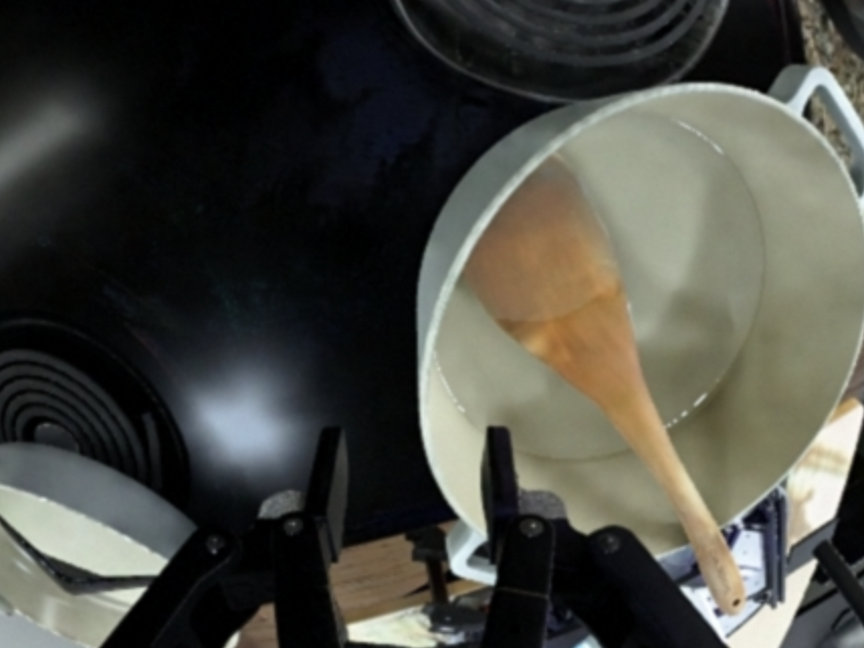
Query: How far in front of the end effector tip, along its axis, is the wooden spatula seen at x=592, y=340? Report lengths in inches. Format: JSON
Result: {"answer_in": 4.3}
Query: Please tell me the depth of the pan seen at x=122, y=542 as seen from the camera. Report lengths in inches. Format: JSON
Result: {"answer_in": 13.6}
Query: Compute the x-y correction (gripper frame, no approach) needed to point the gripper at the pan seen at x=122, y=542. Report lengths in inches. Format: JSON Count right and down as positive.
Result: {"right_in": -10.0, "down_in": 7.9}
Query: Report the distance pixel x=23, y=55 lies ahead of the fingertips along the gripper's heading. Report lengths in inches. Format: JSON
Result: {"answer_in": 4.7}
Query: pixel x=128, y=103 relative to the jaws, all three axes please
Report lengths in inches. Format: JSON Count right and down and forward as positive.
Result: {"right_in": -6.2, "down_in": -4.7, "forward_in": 5.0}
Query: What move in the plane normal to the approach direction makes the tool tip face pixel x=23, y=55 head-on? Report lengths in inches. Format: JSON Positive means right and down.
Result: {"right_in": -9.0, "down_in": -6.6}
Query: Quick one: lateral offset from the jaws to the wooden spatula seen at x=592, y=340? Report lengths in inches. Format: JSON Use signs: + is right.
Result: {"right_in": 3.7}
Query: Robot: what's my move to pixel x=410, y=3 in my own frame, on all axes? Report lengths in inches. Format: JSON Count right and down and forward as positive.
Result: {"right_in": -0.2, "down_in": -6.3, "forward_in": 6.2}
